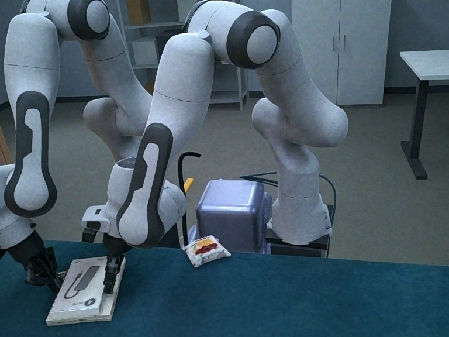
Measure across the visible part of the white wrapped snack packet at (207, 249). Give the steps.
Actual size ≈ 9.7 cm
Edge pixels: (188, 256), (221, 245)
Size in pixels = √((221 − 188)² + (256 − 245)²) = 35 px
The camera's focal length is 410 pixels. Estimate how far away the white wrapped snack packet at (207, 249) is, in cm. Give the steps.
Depth = focal length × actual size ÷ size in pixels = 410 × 9.7 ÷ 35 = 113.6 cm
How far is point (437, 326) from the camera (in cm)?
85.7
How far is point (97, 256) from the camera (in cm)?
117.0
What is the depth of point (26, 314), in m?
0.990
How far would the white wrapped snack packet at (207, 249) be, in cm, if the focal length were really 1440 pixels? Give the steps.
Depth = focal length × actual size ÷ size in pixels = 1440 × 9.7 ÷ 35 = 399.1 cm
